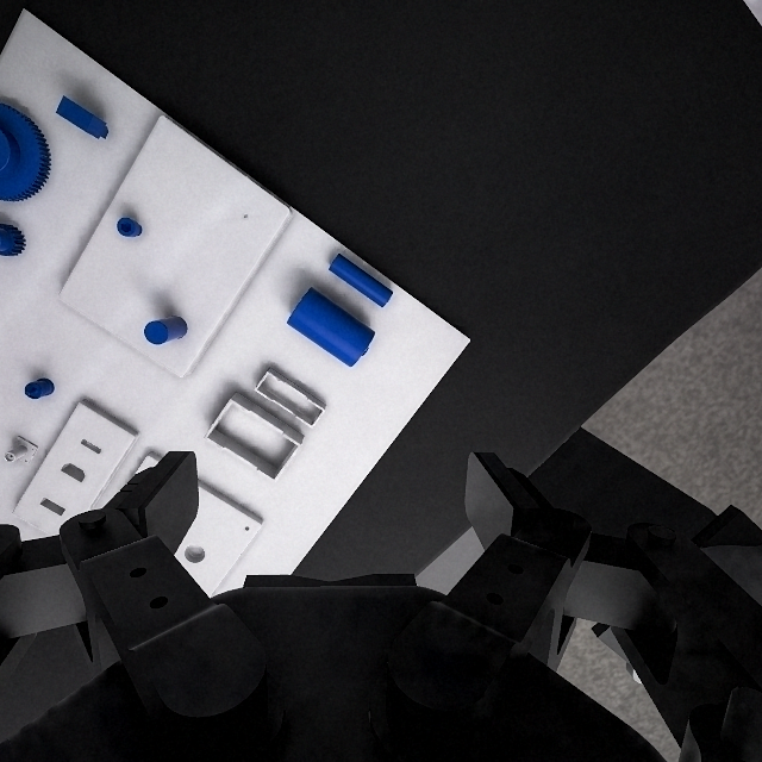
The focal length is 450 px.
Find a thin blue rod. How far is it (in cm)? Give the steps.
Position in the image: (372, 283)
Opposite edges: (333, 261), (389, 301)
Apparent span = sqrt((389 - 333)^2 + (301 - 261)^2) = 69 px
True span ≈ 5.0 cm
Depth = focal length * true span / apparent span = 450 * 5.0 / 69 = 32.6 cm
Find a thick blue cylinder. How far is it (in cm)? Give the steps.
Position in the image: (342, 341)
Opposite edges: (297, 303), (365, 352)
Apparent span = sqrt((365 - 297)^2 + (352 - 303)^2) = 84 px
True span ≈ 5.9 cm
Depth = focal length * true span / apparent span = 450 * 5.9 / 84 = 31.6 cm
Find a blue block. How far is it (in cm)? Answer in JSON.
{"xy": [70, 114], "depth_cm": 29.3}
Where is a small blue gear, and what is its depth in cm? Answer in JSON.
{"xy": [0, 236], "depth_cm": 31.4}
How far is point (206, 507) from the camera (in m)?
0.38
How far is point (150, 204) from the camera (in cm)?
31.8
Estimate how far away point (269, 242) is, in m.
0.33
